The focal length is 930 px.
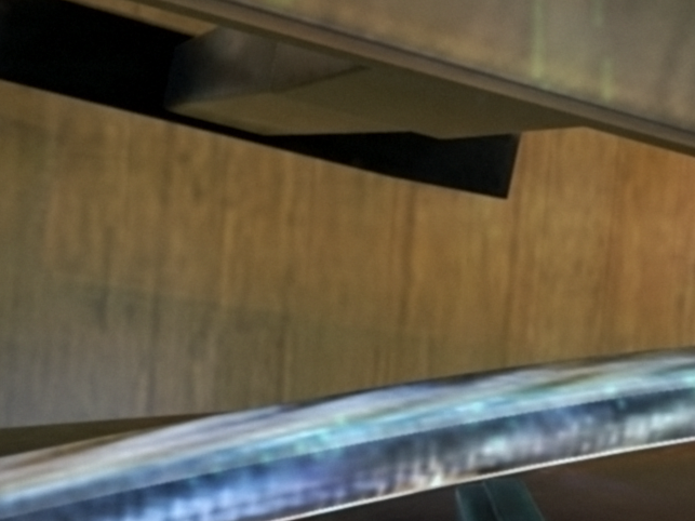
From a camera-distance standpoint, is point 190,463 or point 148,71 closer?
point 190,463

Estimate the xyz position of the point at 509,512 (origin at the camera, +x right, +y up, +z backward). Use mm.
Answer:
(26, -40, -148)

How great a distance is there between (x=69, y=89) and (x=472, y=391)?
2.050 feet

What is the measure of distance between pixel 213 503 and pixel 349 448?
0.076ft

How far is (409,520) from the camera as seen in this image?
228 millimetres

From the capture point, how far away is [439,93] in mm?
360

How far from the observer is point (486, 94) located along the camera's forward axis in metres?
0.30

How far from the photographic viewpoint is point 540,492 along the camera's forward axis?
0.828 feet

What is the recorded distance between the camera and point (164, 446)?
0.15 metres

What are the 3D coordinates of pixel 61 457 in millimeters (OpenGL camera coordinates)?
(-46, -32, -149)

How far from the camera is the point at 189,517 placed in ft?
0.46

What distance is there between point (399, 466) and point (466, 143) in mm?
723

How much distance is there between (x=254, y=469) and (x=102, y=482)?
0.02 meters

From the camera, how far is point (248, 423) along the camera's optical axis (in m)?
0.16

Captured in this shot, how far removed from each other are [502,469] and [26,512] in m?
0.08

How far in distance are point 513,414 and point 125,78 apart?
63.7 cm

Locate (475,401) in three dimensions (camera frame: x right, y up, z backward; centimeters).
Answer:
(2.2, -2.5, -16.3)

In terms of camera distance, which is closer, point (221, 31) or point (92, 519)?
point (92, 519)

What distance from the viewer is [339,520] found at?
0.23m

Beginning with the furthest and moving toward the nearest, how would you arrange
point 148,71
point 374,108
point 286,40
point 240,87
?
1. point 148,71
2. point 240,87
3. point 374,108
4. point 286,40

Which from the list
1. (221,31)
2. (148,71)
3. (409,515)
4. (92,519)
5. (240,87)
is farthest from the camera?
(148,71)

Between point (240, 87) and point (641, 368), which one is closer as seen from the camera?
point (641, 368)

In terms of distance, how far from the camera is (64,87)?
722 mm
